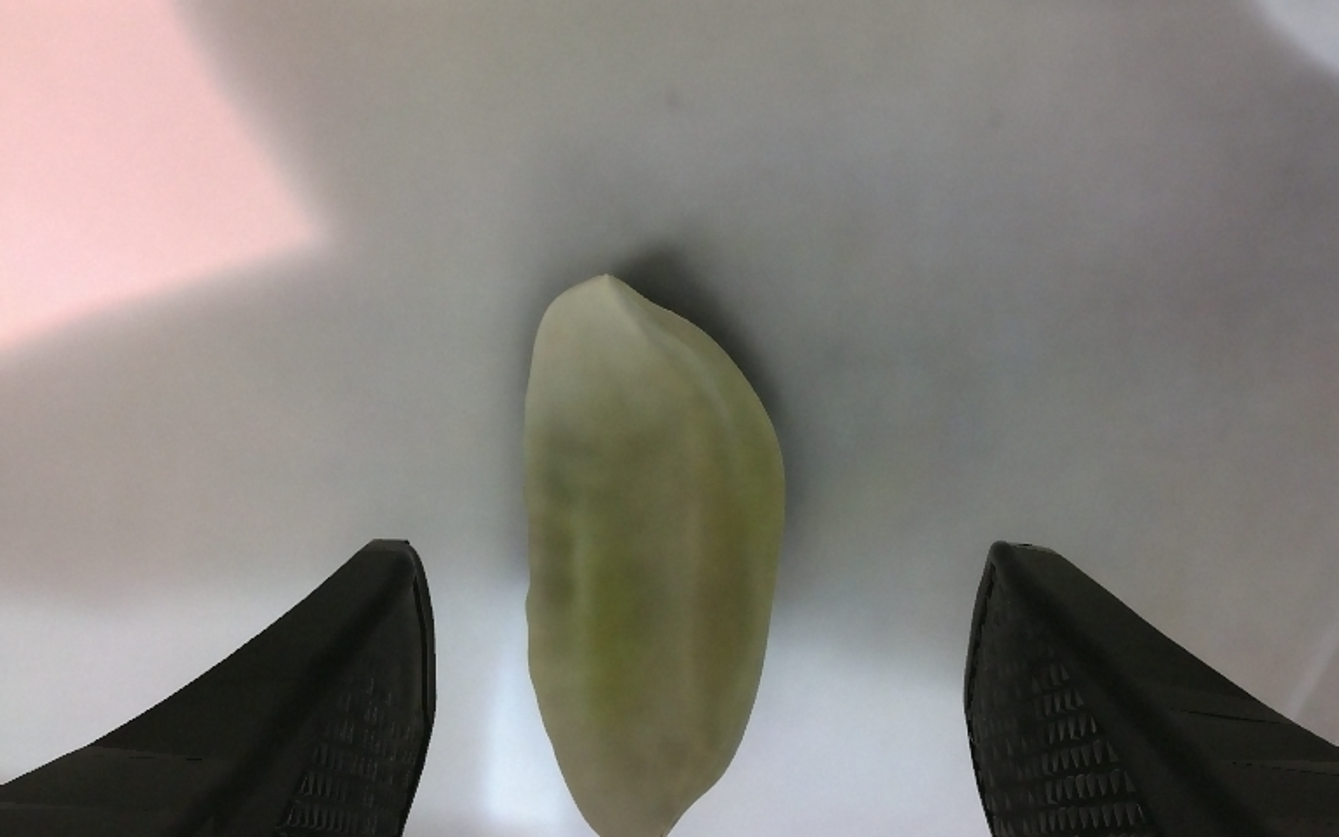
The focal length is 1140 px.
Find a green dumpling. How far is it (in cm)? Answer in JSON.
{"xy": [656, 710], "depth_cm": 12.3}
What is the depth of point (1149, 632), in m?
0.093
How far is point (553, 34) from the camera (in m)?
0.124
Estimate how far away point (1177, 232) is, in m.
0.136
